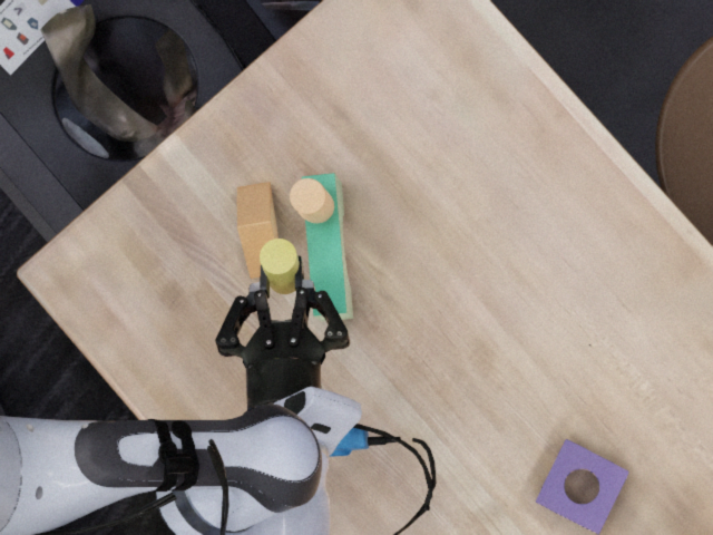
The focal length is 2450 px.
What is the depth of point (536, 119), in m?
2.690
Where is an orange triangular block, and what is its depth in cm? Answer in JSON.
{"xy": [260, 224], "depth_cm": 265.8}
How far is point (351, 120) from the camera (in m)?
2.711
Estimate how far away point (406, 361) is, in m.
2.677
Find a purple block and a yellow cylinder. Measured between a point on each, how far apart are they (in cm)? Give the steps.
Purple block: at (546, 497), depth ≈ 260.8 cm
Yellow cylinder: at (283, 258), depth ≈ 249.4 cm
Difference across the image ≈ 37.6 cm
Depth difference = 260.8 - 249.4 = 11.4 cm
Total distance = sqrt(difference across the image^2 + depth difference^2) = sqrt(37.6^2 + 11.4^2) = 39.3 cm
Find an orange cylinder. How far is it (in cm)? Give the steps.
Pixel: (310, 190)
Edges: (299, 213), (324, 188)
Size in pixels = sqrt((324 - 299)^2 + (213 - 188)^2) = 35 px
Physical size ≈ 3.7 cm
Depth = focal length * physical size / size in pixels = 2450 * 3.7 / 35 = 259.0 cm
